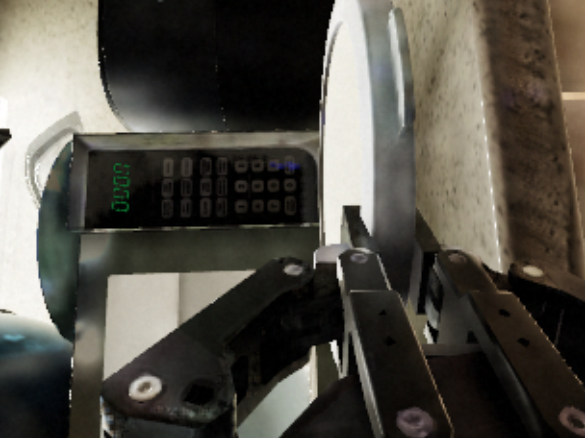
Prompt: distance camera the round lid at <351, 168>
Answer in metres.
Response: 0.193 m

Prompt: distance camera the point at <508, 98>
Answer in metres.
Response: 0.182 m

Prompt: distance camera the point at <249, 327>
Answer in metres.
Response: 0.104 m

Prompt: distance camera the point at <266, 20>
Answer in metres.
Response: 0.506 m

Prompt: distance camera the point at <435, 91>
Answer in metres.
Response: 0.243 m

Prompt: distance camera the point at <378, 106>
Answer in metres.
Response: 0.141 m

